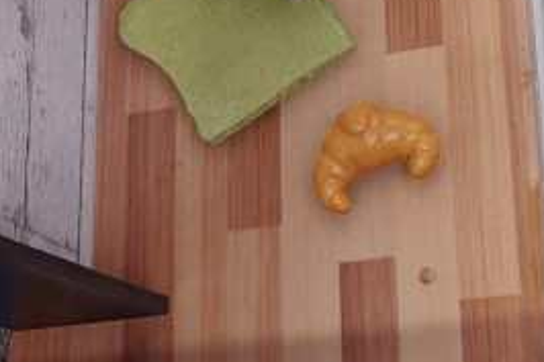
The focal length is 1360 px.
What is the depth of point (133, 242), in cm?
71.2
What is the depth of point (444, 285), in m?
0.65
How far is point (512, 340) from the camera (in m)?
0.63
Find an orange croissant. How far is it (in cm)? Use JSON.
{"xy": [367, 150], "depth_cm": 66.3}
